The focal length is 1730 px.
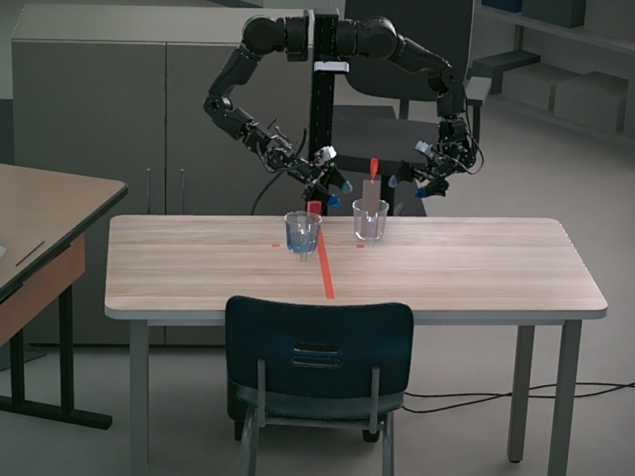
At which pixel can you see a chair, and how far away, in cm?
(370, 373), 410.7 cm

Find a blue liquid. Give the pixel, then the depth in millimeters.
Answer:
(300, 230), 4316 millimeters

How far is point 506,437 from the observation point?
5030 mm

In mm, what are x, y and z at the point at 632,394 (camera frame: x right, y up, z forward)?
(964, -480, 5313)

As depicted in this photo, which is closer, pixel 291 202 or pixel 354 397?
pixel 354 397

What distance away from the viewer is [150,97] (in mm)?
5115

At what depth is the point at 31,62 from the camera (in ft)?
16.58

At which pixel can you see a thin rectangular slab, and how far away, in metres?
[370, 188], 4.521 metres

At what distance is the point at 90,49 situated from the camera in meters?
5.05

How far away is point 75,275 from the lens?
15.599 ft

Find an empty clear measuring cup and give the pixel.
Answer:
[362, 220]

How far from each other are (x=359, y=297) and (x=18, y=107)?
4.785ft

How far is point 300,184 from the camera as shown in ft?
17.21

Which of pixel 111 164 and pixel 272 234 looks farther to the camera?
pixel 111 164

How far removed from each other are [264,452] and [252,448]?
0.876ft

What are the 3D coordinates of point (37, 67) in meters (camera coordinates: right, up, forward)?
(-0.817, 0.499, 5.061)

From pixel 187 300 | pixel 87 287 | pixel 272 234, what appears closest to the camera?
pixel 187 300

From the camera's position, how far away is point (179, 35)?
5132mm

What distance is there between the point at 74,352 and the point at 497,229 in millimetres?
1544

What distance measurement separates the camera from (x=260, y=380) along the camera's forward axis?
4140mm

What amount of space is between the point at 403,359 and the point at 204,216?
2.585 ft
